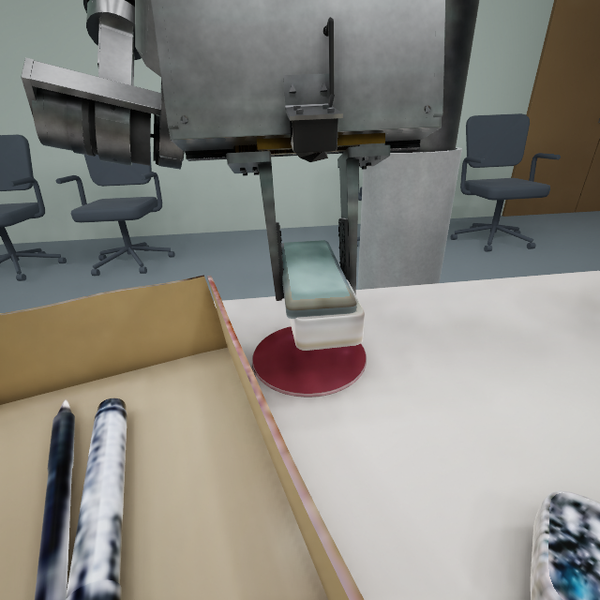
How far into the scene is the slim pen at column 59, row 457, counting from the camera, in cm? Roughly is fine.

About 17cm.

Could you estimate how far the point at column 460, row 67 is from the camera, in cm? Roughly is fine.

About 46cm.

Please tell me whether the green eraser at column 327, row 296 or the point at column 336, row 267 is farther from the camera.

The point at column 336, row 267.

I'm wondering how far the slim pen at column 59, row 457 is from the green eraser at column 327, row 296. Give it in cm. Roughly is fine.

About 17cm.

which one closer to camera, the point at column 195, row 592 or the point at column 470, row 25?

The point at column 195, row 592.

